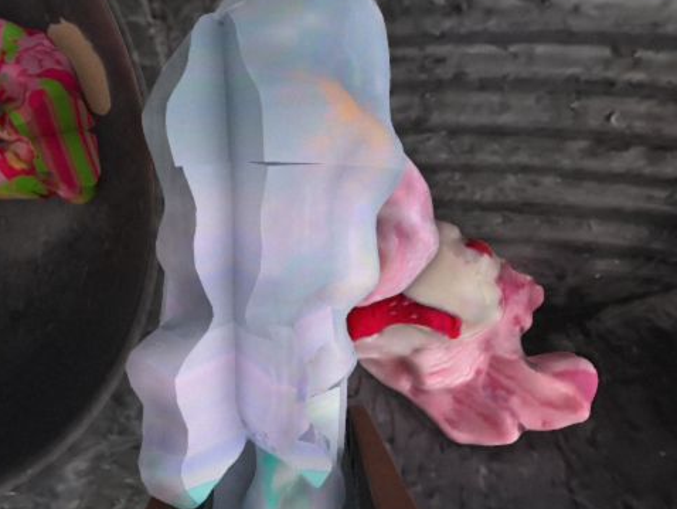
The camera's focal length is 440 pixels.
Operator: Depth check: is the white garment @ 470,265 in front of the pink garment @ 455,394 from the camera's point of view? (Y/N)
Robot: Y
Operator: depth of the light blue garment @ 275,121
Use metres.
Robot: 0.063 metres
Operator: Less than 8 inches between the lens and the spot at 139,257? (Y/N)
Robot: N
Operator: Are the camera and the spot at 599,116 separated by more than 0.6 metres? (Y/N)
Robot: N
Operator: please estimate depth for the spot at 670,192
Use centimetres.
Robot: 33.0 centimetres
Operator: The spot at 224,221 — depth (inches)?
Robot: 2.8 inches
